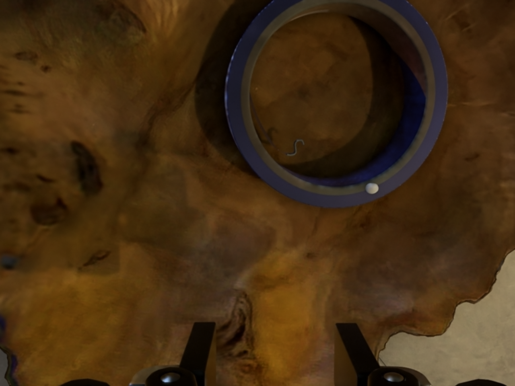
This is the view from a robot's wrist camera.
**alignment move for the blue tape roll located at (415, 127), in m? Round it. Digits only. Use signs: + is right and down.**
(+0.06, -0.07)

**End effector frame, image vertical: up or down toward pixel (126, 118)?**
up

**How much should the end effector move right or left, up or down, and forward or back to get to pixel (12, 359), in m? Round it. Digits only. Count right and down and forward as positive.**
(-0.10, +0.02, +0.03)

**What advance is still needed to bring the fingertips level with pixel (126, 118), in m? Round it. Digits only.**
0.07

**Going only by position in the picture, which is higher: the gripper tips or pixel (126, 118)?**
pixel (126, 118)

